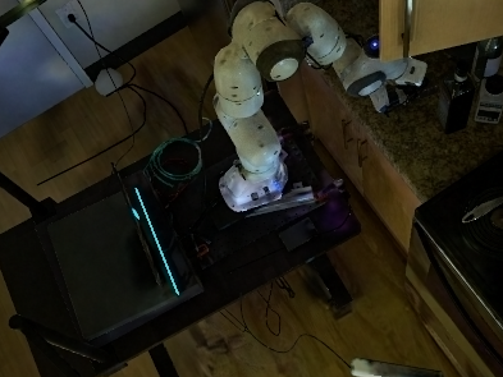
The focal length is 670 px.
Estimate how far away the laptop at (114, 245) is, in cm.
203.7
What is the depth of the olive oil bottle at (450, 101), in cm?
192.9
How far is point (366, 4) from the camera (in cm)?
219.8
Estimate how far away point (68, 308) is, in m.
2.004
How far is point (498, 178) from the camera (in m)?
1.885
